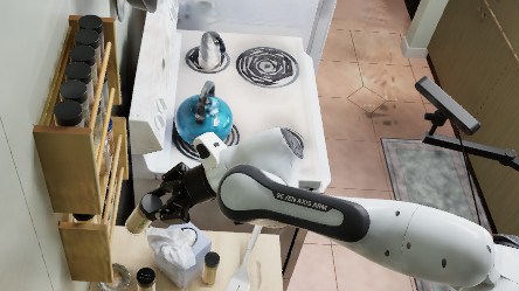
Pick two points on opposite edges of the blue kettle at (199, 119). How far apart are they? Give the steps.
Physical size: about 19.3 cm
Edge pixels: (178, 134), (226, 103)
Size in the image = sqrt((226 - 178)^2 + (134 - 103)^2) = 57 px
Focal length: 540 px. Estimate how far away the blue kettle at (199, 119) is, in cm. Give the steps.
Distance from the camera = focal length * physical size / size in the image = 540 * 19.3 / 57 = 182.8 cm
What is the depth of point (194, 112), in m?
1.770
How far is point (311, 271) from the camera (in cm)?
258.5
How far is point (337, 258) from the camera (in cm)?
264.0
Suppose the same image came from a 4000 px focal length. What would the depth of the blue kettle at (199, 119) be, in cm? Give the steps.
Distance from the camera = focal length * physical size / size in the image = 4000 * 19.3 / 57 = 1354.4 cm
